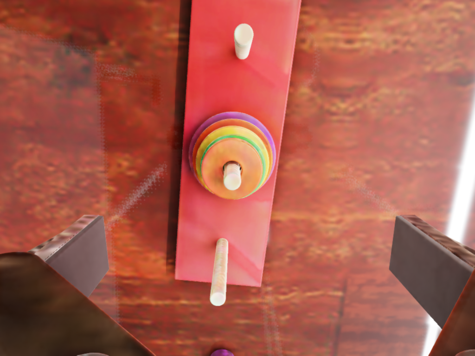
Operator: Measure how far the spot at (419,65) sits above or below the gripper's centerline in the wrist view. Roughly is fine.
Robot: Up: 0.07 metres
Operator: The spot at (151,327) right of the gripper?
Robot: No
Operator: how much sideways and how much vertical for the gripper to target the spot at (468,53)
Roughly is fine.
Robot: Right: 0.14 metres, up: 0.07 metres
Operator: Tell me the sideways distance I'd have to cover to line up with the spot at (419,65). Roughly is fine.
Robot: Right: 0.11 metres
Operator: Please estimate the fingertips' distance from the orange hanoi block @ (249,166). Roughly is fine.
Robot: 0.04 metres
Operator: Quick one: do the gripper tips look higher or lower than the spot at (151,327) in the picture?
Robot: Higher
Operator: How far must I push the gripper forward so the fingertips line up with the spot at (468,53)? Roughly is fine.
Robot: 0.09 metres
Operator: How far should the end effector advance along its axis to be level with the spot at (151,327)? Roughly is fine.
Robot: 0.09 metres
